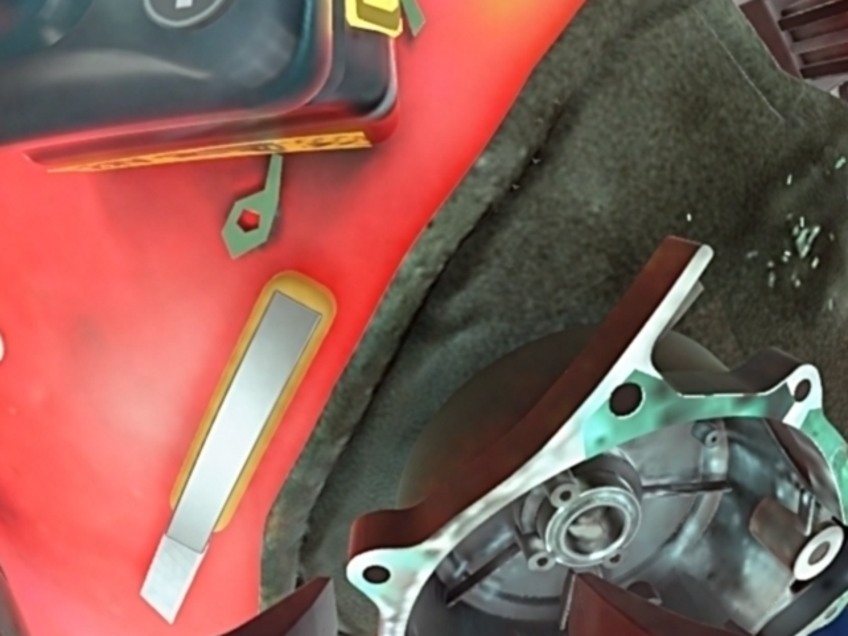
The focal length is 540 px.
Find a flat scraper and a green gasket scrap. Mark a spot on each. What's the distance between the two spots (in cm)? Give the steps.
Flat scraper: pixel (266, 375), depth ≈ 16.3 cm
Green gasket scrap: pixel (241, 246), depth ≈ 17.0 cm
Offset in the image plane ≈ 4.2 cm
Depth offset = 17.0 - 16.3 = 0.7 cm
Distance = √(offset in the image plane² + depth offset²) = √(4.2² + 0.7²) = 4.3 cm
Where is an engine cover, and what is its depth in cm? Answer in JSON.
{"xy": [596, 477], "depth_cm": 16.9}
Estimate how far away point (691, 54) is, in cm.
16.8
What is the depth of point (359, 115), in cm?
12.6
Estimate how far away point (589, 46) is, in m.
0.162
